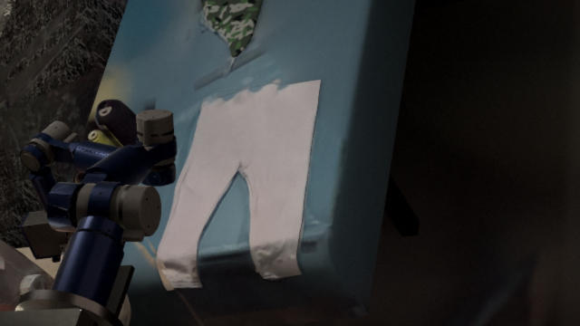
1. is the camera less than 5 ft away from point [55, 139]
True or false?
false
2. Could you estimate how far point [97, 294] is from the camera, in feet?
5.8 ft
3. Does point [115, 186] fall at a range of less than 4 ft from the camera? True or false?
false
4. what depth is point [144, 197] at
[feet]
6.0 ft
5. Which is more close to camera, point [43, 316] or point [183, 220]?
point [43, 316]
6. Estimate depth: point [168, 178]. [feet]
7.1 ft
